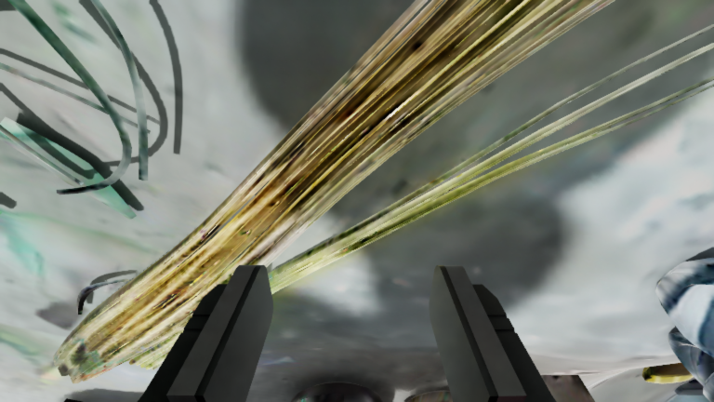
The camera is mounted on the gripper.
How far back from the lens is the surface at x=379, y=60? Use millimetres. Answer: 130 millimetres
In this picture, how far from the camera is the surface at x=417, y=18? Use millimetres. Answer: 123 millimetres
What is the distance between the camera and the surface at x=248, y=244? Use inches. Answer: 7.2 inches
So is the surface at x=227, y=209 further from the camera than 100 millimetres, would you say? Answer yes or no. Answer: Yes
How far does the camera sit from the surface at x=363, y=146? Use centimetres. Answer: 14.6 centimetres
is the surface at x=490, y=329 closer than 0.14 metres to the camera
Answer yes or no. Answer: Yes
